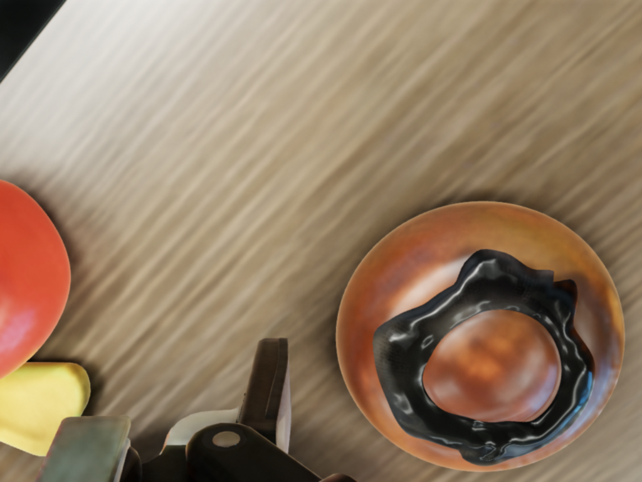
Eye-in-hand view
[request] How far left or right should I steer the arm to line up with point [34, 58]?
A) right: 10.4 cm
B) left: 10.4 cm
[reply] B
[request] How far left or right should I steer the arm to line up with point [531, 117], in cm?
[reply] Right: 1.1 cm.
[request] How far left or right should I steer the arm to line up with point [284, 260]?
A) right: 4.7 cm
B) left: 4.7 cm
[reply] B
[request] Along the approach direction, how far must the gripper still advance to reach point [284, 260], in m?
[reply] 0.014 m.
